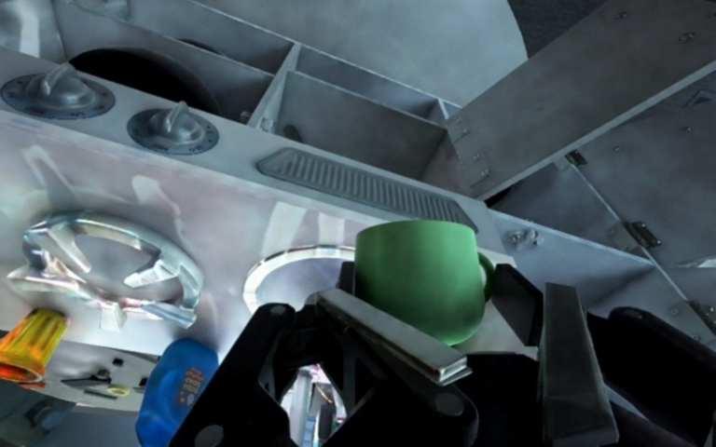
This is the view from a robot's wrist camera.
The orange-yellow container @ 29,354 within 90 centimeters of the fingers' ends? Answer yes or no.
Yes.
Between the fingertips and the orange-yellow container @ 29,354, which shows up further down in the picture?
The orange-yellow container @ 29,354.
